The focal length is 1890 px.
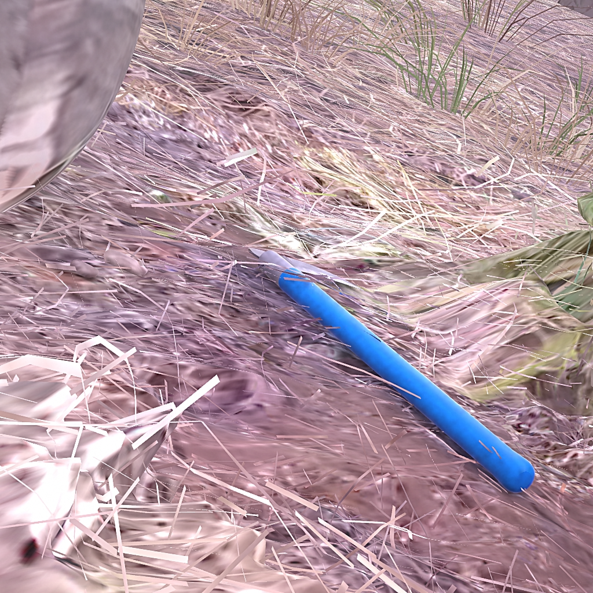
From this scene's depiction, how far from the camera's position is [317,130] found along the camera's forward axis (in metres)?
2.74

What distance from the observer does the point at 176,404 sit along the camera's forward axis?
1.55 m

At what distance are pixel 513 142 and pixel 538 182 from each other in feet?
1.29

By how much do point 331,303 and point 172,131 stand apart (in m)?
0.81

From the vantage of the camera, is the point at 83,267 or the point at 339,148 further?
the point at 339,148

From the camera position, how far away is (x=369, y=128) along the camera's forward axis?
9.624 ft

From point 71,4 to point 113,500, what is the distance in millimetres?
901

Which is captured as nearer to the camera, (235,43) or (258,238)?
(258,238)

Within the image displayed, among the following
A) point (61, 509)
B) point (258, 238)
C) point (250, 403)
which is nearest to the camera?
point (61, 509)

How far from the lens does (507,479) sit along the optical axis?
1.56 meters

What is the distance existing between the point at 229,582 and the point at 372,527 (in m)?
0.40

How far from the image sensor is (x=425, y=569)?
53.42 inches

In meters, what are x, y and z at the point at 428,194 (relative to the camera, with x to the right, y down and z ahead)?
(0.190, -0.146, 2.714)

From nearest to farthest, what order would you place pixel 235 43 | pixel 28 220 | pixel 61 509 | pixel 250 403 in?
pixel 61 509 < pixel 250 403 < pixel 28 220 < pixel 235 43

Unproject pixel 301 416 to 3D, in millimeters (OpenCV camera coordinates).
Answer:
(4, 101, 1594)

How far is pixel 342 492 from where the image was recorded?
1445 mm

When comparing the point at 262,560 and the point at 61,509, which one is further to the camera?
the point at 262,560

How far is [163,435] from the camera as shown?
1189 mm

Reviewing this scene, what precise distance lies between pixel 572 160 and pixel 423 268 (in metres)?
1.35

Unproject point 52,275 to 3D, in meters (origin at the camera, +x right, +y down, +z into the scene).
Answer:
(-0.222, -0.019, 1.722)

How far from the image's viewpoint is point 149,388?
1.53m

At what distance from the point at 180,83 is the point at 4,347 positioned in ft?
4.05

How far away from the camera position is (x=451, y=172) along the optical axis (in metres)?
2.85
